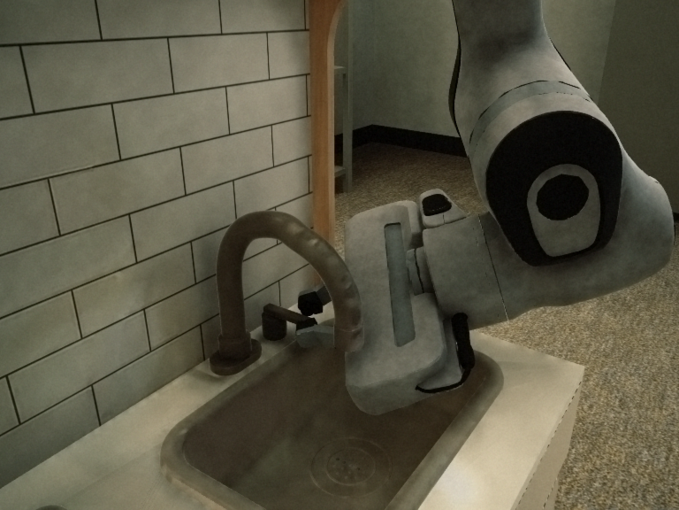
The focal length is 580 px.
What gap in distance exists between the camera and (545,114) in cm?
34.7

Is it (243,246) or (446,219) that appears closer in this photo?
(243,246)

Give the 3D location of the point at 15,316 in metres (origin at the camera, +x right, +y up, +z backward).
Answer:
(-0.187, -0.036, -0.351)

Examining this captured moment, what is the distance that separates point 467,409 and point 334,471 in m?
0.113

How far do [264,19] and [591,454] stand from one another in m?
1.015

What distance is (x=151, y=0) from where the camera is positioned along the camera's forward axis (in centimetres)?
37.3

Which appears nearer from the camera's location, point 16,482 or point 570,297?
point 16,482

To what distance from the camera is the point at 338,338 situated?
1.319ft

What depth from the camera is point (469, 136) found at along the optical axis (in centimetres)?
41.0

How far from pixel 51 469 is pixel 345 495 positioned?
195mm

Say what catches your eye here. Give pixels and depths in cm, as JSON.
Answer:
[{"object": "faucet", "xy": [300, 234], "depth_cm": 39.4}, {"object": "tap lever", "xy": [277, 320], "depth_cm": 50.8}]

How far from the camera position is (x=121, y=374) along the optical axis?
42.4 centimetres

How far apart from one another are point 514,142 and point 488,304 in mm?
129

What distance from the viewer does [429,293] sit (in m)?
0.440

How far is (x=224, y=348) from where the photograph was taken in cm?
47.2

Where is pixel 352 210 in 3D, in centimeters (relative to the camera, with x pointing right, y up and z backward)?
(5.4, 18.2, -237.1)

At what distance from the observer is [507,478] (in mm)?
365
